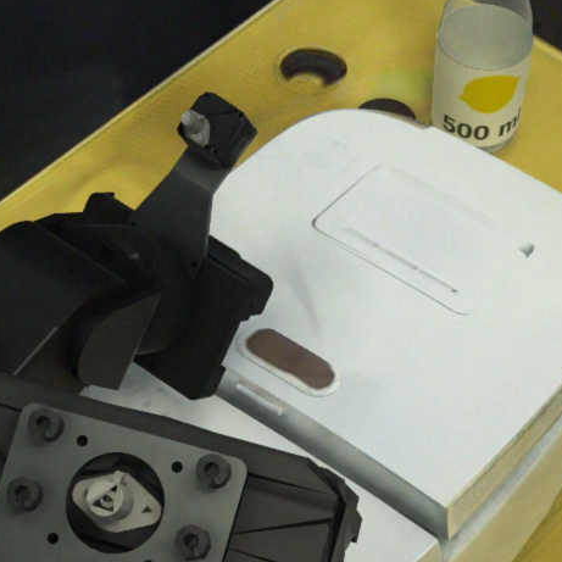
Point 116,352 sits 90.3 cm from the camera.
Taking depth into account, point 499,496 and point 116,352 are 25.3 cm apart.
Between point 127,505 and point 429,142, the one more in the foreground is point 127,505.
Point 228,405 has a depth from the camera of 103.4 cm.
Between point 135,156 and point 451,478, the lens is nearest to point 451,478.
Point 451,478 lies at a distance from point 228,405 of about 12.6 cm.
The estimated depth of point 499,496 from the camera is 104.9 cm.
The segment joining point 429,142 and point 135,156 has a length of 31.7 cm.
